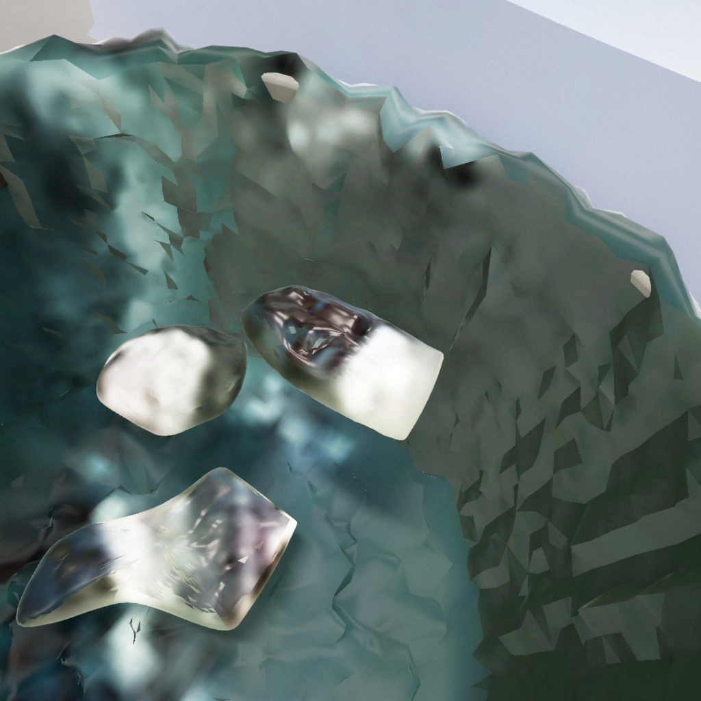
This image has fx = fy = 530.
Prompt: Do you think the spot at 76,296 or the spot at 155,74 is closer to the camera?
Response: The spot at 155,74.

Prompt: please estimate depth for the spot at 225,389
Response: Roughly 160 mm.

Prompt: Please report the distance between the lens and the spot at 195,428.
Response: Roughly 217 mm.

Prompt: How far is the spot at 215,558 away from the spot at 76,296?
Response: Roughly 99 mm.

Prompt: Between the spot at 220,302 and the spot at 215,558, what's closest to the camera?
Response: The spot at 215,558.

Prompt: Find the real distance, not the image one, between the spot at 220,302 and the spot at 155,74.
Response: Roughly 89 mm.

